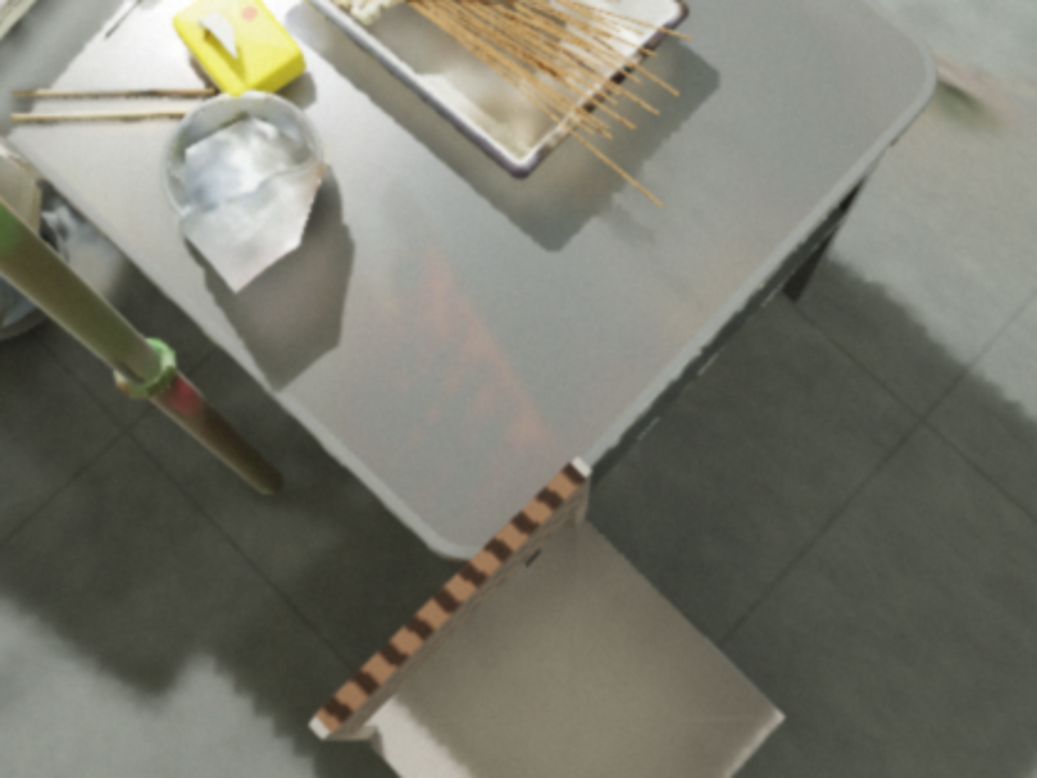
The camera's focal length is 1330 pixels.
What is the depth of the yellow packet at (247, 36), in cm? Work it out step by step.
Physical size ≈ 9.4 cm
Edge pixels: (205, 69), (274, 16)
Size in the image = √((274 - 205)² + (69 - 16)²) = 87 px
Distance = focal length · physical size / size in the image = 1330 · 9.4 / 87 = 143.7 cm
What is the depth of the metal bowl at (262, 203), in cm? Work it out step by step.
Physical size ≈ 16.6 cm
Edge pixels: (185, 222), (314, 126)
Size in the image = √((314 - 185)² + (222 - 126)²) = 161 px
Distance = focal length · physical size / size in the image = 1330 · 16.6 / 161 = 137.1 cm
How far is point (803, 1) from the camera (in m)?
1.496
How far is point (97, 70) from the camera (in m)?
1.448
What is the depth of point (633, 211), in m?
1.409
